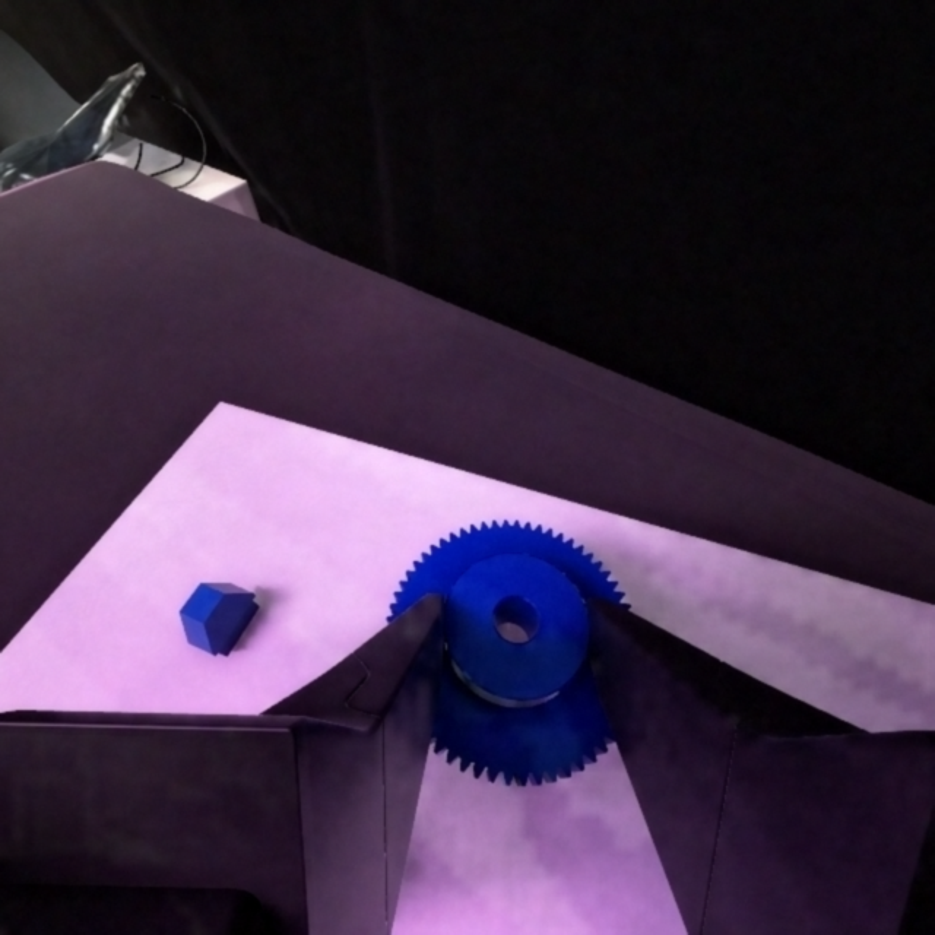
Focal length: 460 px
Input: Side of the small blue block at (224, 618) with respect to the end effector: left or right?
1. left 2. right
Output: 1
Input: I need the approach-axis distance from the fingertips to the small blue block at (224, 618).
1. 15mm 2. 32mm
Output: 2
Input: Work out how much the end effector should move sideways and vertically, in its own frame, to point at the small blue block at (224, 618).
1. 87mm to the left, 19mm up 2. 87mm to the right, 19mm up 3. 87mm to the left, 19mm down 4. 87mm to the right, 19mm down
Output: 3
